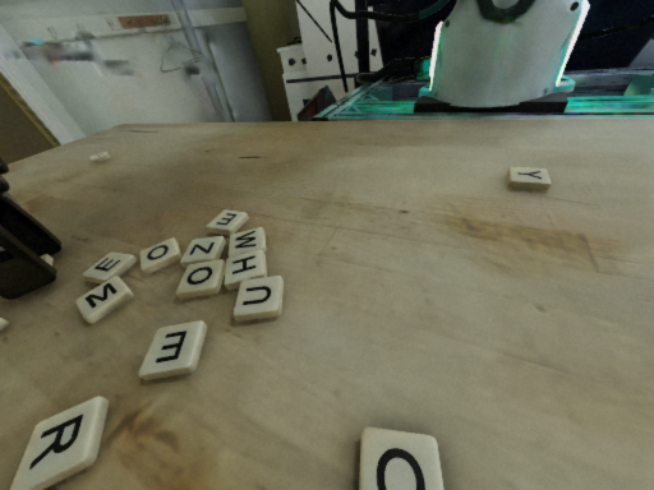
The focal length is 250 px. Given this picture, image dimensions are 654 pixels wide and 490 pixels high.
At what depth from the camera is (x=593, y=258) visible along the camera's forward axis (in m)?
0.10

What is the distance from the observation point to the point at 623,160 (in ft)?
0.50

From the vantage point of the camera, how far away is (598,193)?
0.13 metres

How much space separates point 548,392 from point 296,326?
0.08 m

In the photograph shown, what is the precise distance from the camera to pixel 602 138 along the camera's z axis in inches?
6.89

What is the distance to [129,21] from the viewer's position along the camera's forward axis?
1.39m

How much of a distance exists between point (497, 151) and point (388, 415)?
0.19m

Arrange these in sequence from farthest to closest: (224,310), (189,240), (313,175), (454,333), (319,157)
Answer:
(319,157) → (313,175) → (189,240) → (224,310) → (454,333)

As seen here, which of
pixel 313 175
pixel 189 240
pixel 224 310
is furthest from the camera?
pixel 313 175

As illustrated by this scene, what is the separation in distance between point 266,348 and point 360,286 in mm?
45

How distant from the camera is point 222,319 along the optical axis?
4.11 inches

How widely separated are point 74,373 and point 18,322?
0.06 m

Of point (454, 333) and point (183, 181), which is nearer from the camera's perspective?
point (454, 333)

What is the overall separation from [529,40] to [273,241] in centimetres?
35.8

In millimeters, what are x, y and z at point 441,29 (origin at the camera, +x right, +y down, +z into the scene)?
(149, -280, 326)

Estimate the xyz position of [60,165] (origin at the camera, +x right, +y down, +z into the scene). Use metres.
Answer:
(-0.328, -0.098, 0.309)

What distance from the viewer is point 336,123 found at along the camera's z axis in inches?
11.19

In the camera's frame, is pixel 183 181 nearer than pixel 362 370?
No

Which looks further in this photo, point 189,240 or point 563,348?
point 189,240

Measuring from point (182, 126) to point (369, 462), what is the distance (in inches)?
17.63

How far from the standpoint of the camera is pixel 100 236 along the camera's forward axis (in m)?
0.17

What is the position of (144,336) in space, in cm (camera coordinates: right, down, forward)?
(-7.5, 3.8, 10.4)

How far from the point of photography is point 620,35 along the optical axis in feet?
1.27
